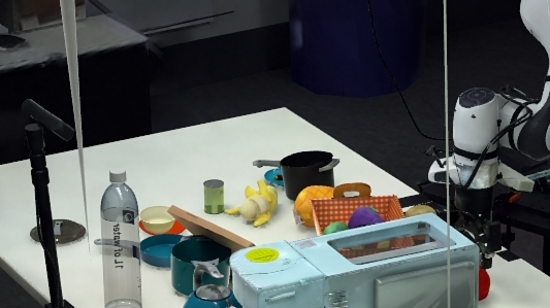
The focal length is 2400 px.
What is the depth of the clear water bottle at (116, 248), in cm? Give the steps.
Real size ≈ 7.2 cm
Edges: (102, 249), (140, 247)
Size in pixels = √((140 - 102)² + (249 - 247)²) = 38 px
Depth = focal length · real size / size in pixels = 2400 · 7.2 / 38 = 454.7 cm
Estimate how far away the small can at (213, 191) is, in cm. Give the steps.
Real size ≈ 7.4 cm
Edges: (213, 179), (214, 214)
Size in pixels = √((214 - 213)² + (214 - 179)²) = 35 px
Depth = focal length · real size / size in pixels = 2400 · 7.4 / 35 = 507.4 cm
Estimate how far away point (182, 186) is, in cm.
522.3
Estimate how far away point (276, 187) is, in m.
5.216
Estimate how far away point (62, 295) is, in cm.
465.0
